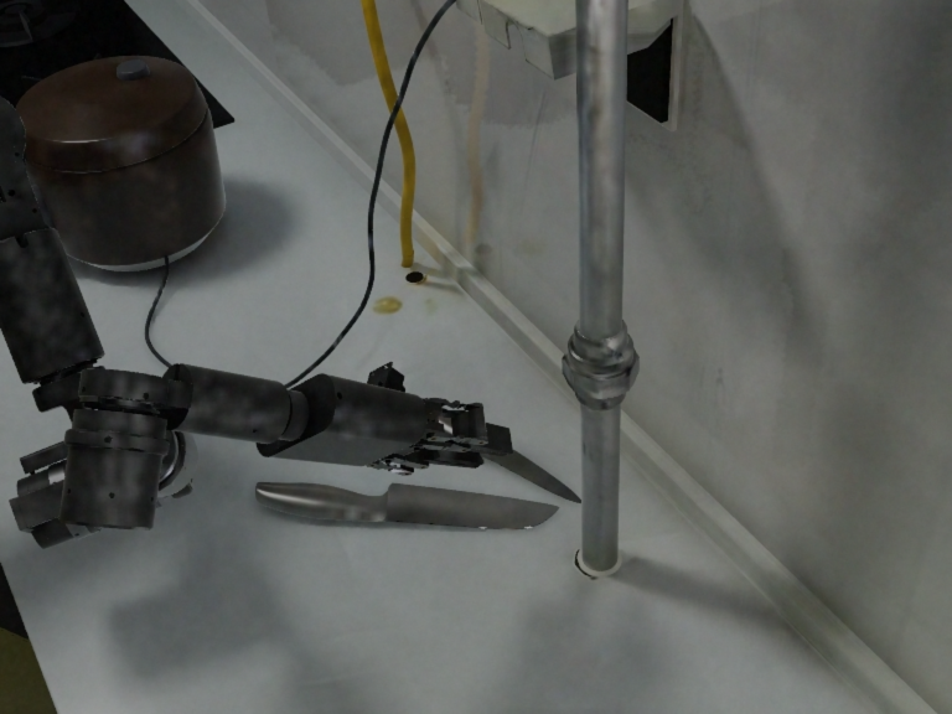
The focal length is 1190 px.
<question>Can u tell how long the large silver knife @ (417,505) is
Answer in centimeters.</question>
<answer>Approximately 29.5 centimetres.</answer>
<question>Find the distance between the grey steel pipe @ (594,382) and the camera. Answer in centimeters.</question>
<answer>Approximately 92.8 centimetres.</answer>
